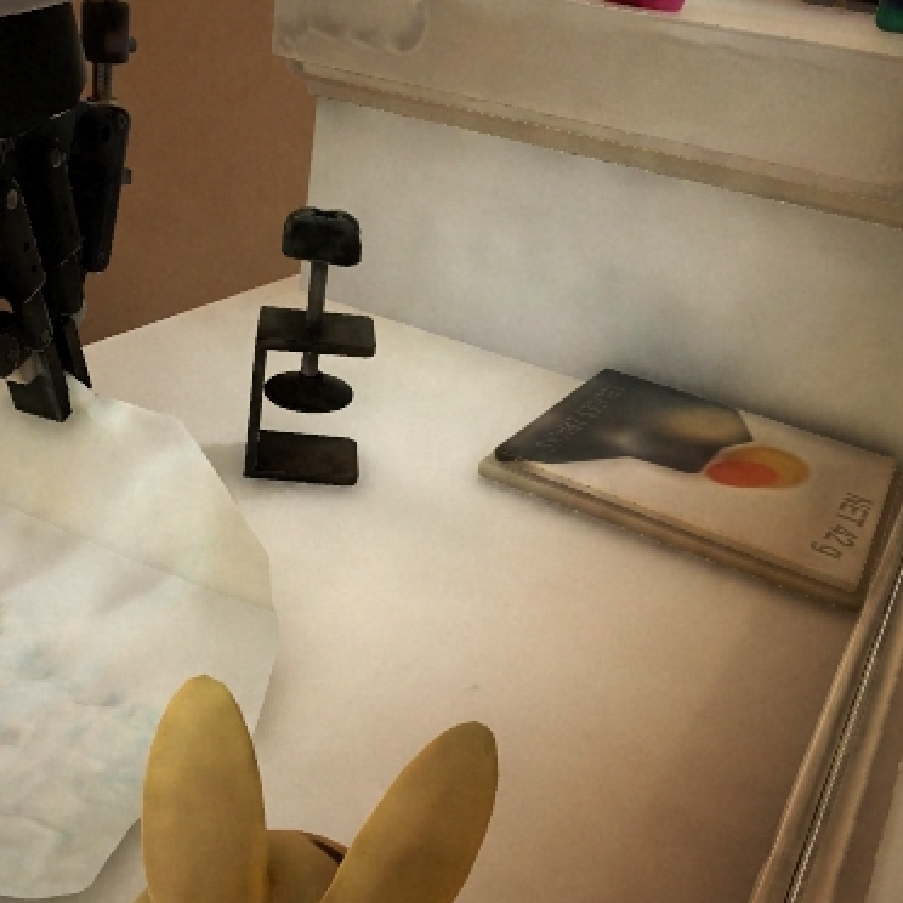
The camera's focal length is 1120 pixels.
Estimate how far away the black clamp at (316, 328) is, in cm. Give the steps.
True span ~ 12.8 cm
Edge pixels: (301, 482), (328, 211)
Span in pixels = sqrt((328 - 301)**2 + (482 - 211)**2) = 272 px
Depth = focal length * true span / span in pixels = 1120 * 12.8 / 272 = 52.7 cm
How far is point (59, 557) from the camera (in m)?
0.41
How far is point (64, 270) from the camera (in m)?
0.39
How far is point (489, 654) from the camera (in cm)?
43.5
